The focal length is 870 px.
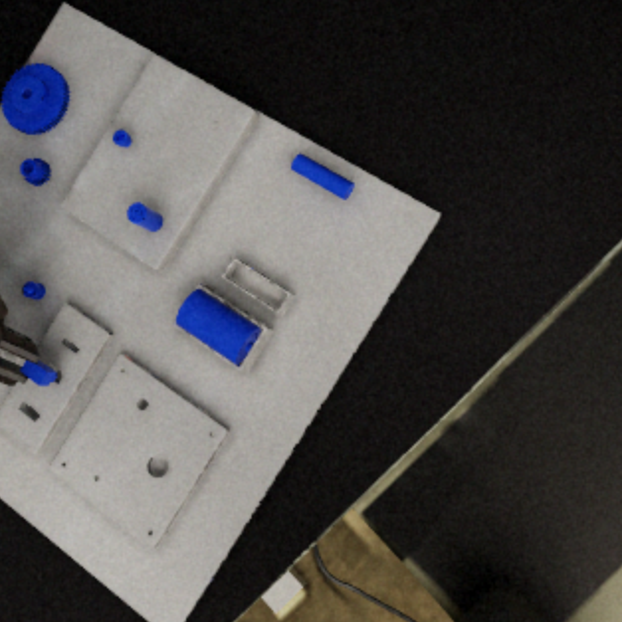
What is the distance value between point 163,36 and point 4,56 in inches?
6.06

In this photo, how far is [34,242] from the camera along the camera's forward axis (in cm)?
72.8

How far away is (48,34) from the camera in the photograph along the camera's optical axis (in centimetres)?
74.4

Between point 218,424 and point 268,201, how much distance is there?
0.18 meters

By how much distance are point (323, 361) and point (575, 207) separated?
0.708 feet

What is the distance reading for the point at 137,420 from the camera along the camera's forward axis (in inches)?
27.07

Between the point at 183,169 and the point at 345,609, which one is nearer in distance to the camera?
the point at 183,169

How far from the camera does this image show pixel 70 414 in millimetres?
707

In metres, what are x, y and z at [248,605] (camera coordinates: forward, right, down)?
(0.674, -0.048, 0.222)

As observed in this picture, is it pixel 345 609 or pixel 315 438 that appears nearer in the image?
pixel 315 438

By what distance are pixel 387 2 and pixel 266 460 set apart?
374mm

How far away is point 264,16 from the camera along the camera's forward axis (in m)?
0.71

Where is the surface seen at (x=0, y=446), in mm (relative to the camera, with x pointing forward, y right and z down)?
(717, -259, 113)

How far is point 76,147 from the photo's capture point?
0.73 metres

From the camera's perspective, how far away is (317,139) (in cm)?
69.6

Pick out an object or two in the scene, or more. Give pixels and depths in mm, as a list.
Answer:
- large blue gear (38, 102): 717 mm
- thick blue cylinder (212, 319): 657 mm

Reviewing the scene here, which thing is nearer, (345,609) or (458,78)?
(458,78)

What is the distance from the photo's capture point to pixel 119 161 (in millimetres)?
705
